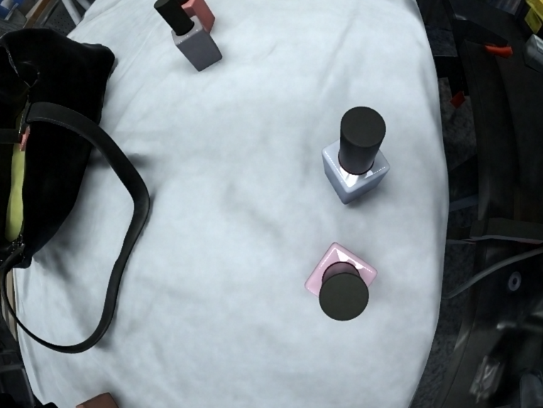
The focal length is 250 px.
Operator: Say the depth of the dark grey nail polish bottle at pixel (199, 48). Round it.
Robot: 0.18 meters
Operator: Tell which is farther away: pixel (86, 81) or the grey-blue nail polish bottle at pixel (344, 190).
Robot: pixel (86, 81)
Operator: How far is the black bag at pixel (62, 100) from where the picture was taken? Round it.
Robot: 0.16 meters
